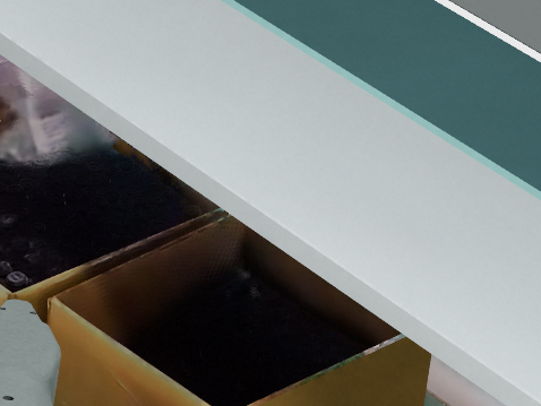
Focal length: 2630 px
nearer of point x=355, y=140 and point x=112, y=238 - point x=355, y=140
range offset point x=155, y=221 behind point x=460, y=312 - 73 cm
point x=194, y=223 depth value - 312 cm
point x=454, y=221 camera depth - 254 cm
